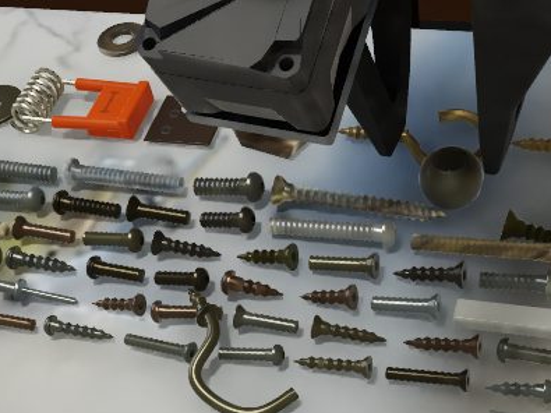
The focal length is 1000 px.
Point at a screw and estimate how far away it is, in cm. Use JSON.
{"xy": [255, 193], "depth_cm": 28.6}
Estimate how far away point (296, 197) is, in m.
0.28
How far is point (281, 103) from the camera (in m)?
0.14
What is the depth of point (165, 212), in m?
0.29
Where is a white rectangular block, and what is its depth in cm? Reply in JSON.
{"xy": [511, 323], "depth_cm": 24.6}
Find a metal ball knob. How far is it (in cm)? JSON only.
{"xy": [454, 169], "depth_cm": 28.1}
